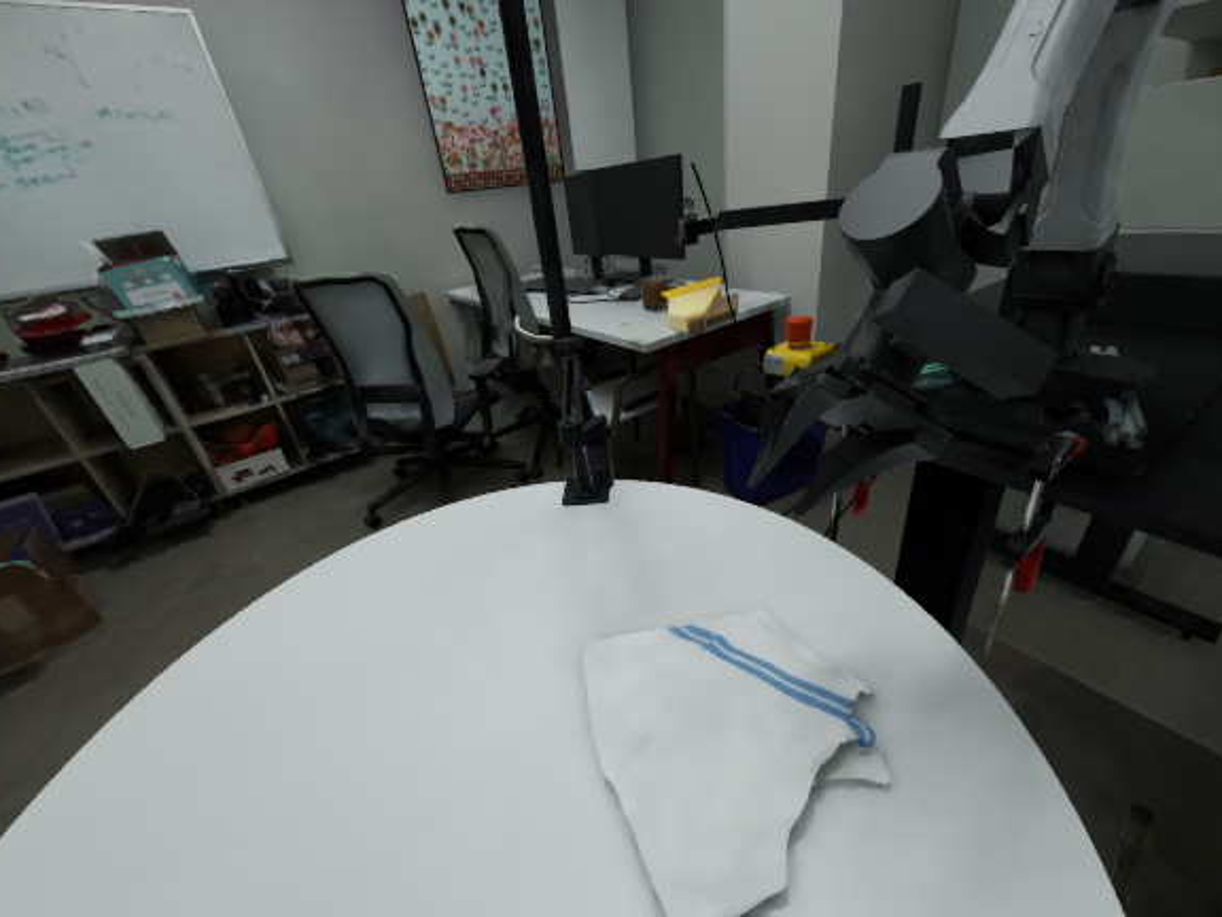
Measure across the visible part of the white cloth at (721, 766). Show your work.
True size: about 22.0 cm
Edge pixels: (615, 788), (875, 736)
Size in the image = sqrt((875 - 615)^2 + (788 - 736)^2) = 265 px
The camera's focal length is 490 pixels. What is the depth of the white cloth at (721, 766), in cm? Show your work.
Depth = focal length * true size / size in the image = 490 * 22.0 / 265 = 40.7 cm
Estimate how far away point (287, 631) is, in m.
0.606
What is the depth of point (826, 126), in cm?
153.4
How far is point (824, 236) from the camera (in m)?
1.675
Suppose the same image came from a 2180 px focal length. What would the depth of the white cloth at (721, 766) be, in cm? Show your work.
Depth = focal length * true size / size in the image = 2180 * 22.0 / 265 = 181.0 cm
